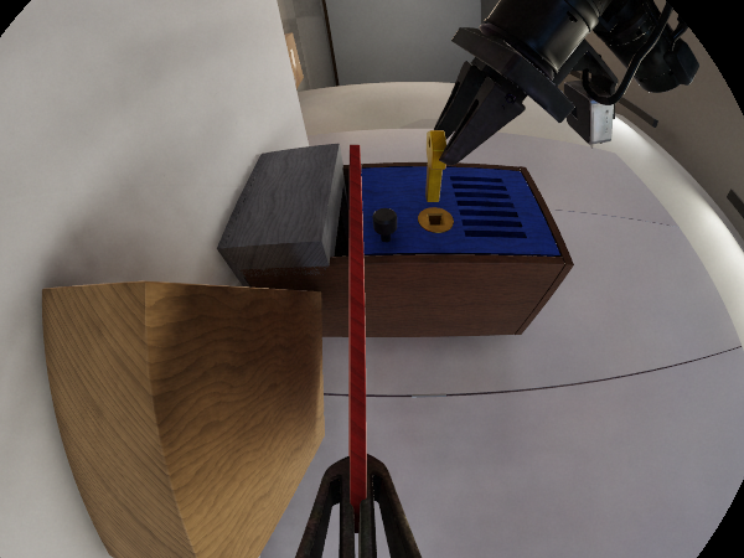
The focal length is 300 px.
Tell the distance of the fingers tips to the block near 233,418.

approximately 6.4 cm

How much should the hand move in the plane at right angles to the fingers to point right at the key near 434,139?

right 5.9 cm / up 13.1 cm

gripper pushed 26 cm where it points... still short of the key near 434,139?

no

